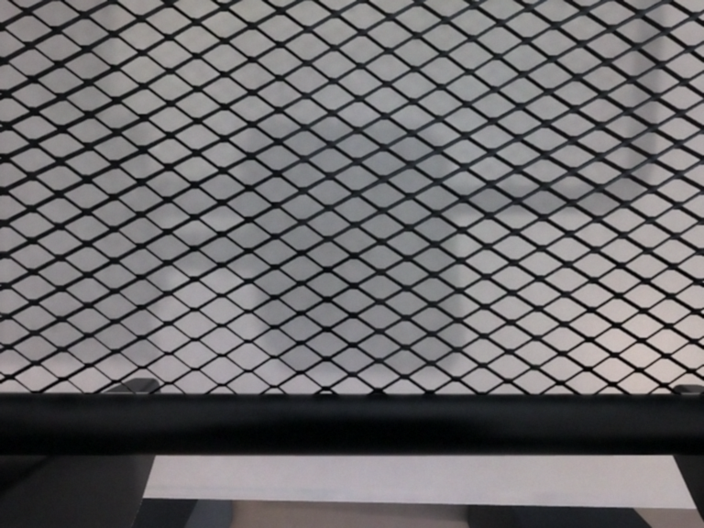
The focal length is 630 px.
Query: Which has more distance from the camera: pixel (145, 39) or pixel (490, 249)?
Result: Pixel (145, 39).
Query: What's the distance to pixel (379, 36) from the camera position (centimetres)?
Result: About 16.9 centimetres.
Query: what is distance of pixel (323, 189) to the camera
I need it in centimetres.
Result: About 17.2 centimetres.
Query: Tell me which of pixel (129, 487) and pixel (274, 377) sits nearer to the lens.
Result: Pixel (129, 487).
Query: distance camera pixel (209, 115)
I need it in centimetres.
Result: About 7.1 centimetres.
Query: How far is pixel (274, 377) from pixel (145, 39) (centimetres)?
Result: About 9.8 centimetres.
